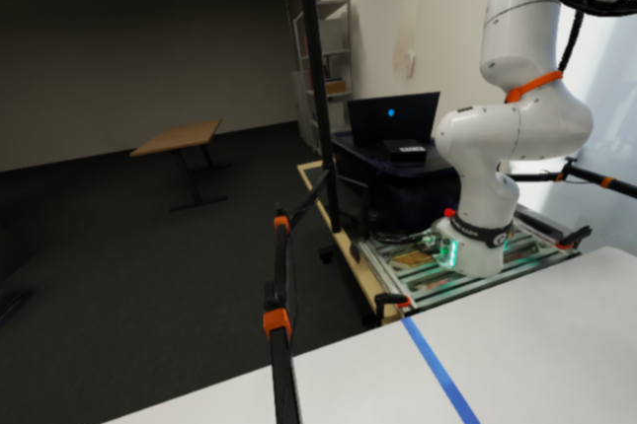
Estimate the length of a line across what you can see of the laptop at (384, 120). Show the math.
Real size ≈ 30.4 cm
Endpoints: (350, 124), (435, 116)
Size in the image = √((435 − 350)² + (124 − 116)²) = 85 px
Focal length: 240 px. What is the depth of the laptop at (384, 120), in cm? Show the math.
Distance = focal length × real size ÷ size in the image = 240 × 30.4 ÷ 85 = 85.8 cm
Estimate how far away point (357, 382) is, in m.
0.446
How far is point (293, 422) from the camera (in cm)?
18.5
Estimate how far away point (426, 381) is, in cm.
43.4
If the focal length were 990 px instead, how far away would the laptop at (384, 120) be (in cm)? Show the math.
Distance = focal length × real size ÷ size in the image = 990 × 30.4 ÷ 85 = 354.1 cm
